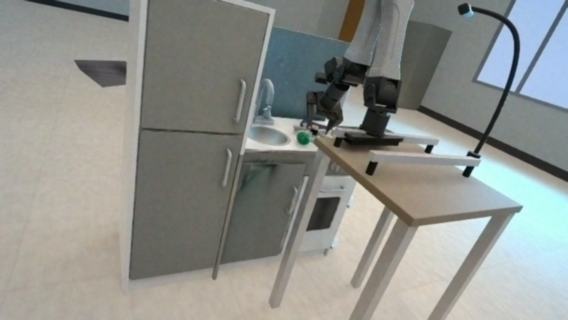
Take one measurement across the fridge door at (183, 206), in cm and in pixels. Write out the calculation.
True span ≈ 26.0 cm
Endpoints: (134, 203), (226, 210)
Span in pixels = √((226 − 134)² + (210 − 203)²) = 92 px
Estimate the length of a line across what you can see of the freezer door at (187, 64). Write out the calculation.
True span ≈ 25.9 cm
Endpoints: (144, 61), (256, 69)
Span in pixels = √((256 − 144)² + (69 − 61)²) = 112 px
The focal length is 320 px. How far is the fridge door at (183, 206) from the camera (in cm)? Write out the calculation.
Distance from the camera = focal length × true span / span in pixels = 320 × 26.0 / 92 = 90.4 cm
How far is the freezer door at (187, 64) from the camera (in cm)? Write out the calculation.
Distance from the camera = focal length × true span / span in pixels = 320 × 25.9 / 112 = 74.0 cm
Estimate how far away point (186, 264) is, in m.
1.016
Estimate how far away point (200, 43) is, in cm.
72.1
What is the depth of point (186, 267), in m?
1.022
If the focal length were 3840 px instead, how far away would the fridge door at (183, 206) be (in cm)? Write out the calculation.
Distance from the camera = focal length × true span / span in pixels = 3840 × 26.0 / 92 = 1085.2 cm
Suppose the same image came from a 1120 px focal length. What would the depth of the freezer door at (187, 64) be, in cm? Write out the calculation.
Distance from the camera = focal length × true span / span in pixels = 1120 × 25.9 / 112 = 259.0 cm
